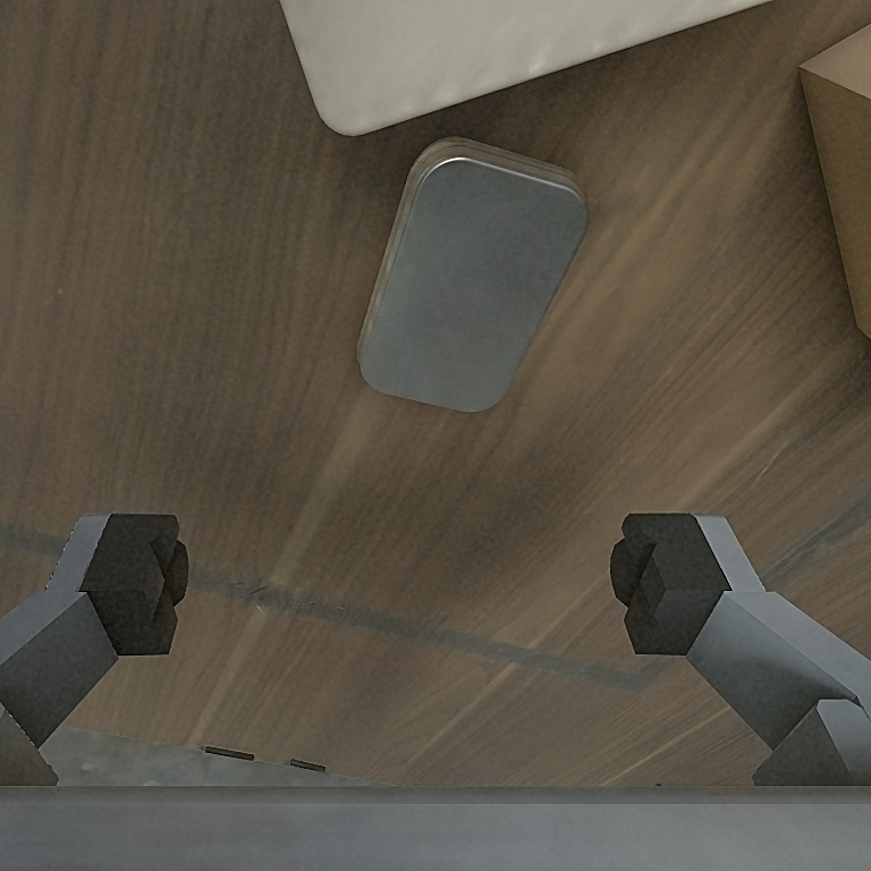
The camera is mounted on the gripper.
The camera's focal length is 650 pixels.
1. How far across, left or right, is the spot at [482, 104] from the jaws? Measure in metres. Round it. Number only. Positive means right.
0.03
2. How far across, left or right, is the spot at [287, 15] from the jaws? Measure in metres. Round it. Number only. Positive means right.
-0.02
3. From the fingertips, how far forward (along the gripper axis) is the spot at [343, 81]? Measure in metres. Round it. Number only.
0.04
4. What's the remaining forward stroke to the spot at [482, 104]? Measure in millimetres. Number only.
155
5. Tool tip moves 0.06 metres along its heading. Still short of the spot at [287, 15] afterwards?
no
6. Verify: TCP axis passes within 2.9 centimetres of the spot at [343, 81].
no
